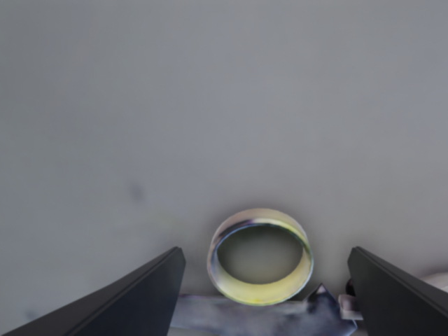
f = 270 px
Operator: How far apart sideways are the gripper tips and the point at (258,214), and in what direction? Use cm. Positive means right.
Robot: -0.3
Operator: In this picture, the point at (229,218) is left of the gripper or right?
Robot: left
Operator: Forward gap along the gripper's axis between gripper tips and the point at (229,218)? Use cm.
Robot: 0.8
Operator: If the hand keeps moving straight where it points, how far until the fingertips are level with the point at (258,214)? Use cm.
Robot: 0.7
